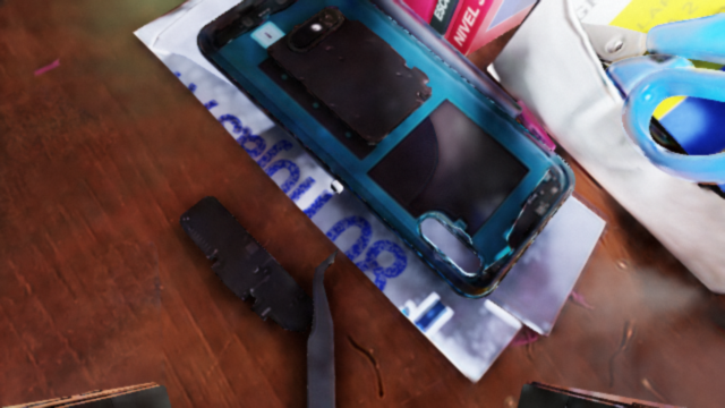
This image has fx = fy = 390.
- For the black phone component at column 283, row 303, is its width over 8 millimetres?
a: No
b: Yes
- b: Yes
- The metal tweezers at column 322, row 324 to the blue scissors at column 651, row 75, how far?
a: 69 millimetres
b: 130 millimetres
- b: 130 millimetres
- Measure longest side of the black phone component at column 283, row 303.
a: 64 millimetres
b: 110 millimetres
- a: 64 millimetres
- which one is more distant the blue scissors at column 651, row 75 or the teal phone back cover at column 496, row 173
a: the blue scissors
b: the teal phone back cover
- b: the teal phone back cover
